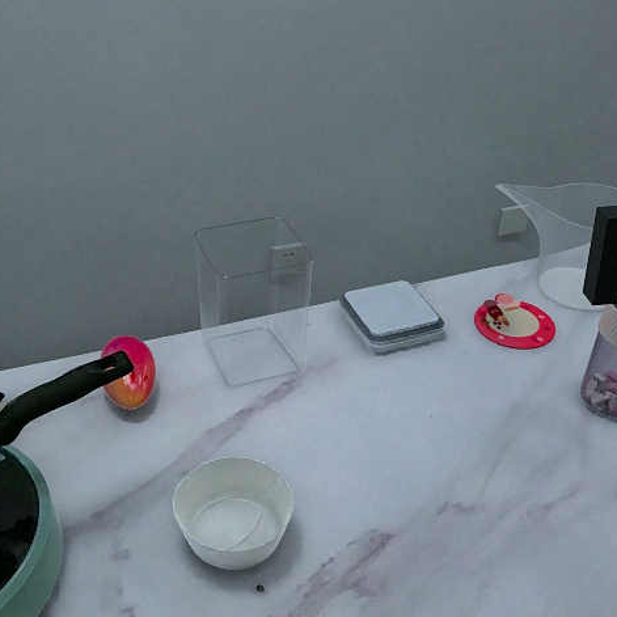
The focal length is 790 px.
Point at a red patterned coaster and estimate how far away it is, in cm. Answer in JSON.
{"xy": [519, 326], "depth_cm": 110.1}
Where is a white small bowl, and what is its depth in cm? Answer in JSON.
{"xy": [236, 519], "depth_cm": 80.8}
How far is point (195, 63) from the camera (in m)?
1.608
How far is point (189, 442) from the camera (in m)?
0.899
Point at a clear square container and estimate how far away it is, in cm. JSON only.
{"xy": [237, 322], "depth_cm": 91.2}
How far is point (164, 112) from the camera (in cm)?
163.9
